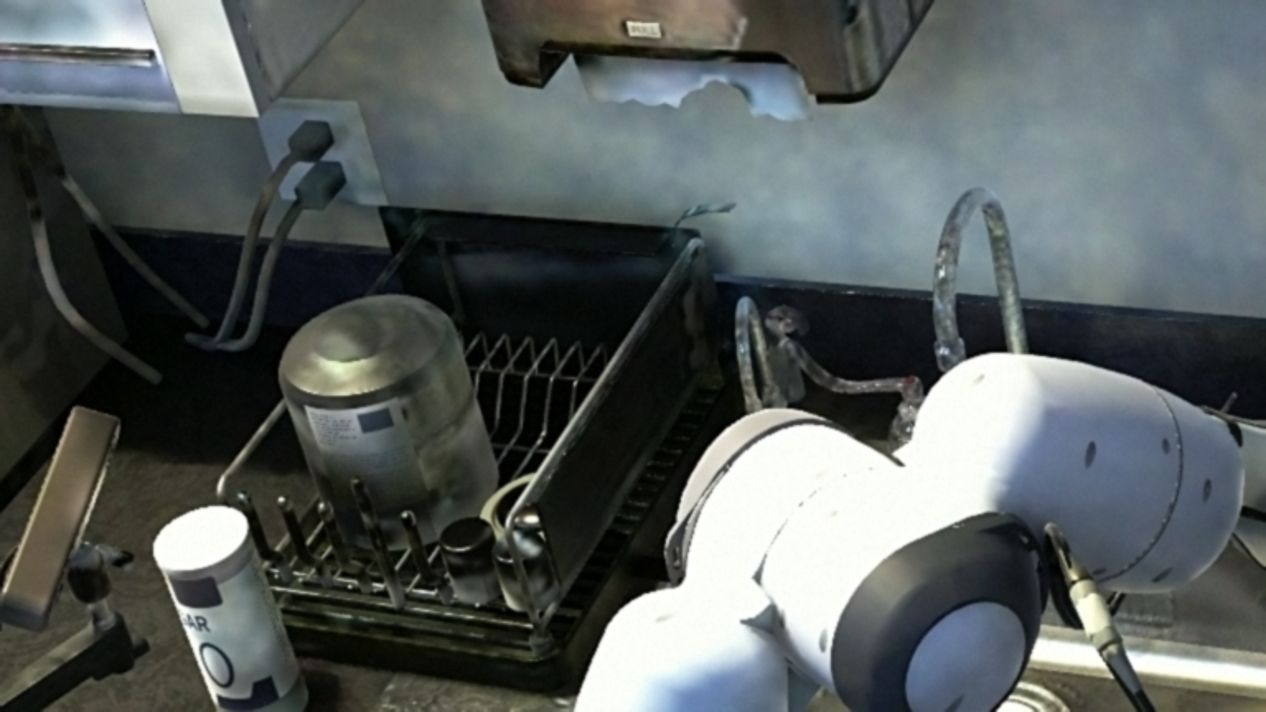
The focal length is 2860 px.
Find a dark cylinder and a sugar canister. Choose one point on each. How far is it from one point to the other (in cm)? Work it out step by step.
Dark cylinder: at (462, 564), depth ≈ 225.0 cm
Sugar canister: at (228, 595), depth ≈ 220.8 cm
Difference in the image plane ≈ 17.9 cm
Depth difference = 225.0 - 220.8 = 4.2 cm
Total distance = √(difference in the image plane² + depth difference²) = √(17.9² + 4.2²) = 18.4 cm
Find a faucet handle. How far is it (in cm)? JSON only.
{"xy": [915, 391], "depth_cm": 238.0}
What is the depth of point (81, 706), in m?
2.371
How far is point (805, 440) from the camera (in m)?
1.436
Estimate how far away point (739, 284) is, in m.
2.497
